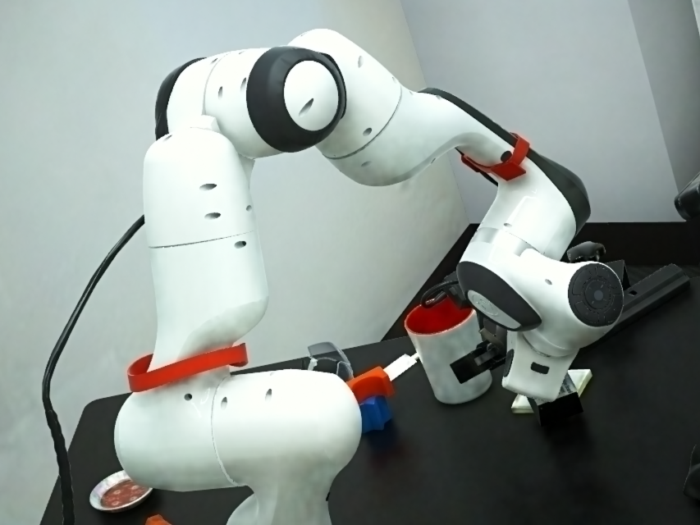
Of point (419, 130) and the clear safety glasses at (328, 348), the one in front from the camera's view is point (419, 130).
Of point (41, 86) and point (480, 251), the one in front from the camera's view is point (480, 251).
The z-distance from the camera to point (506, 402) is 10.1ft.
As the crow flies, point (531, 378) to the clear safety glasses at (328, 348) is 1.7ft.
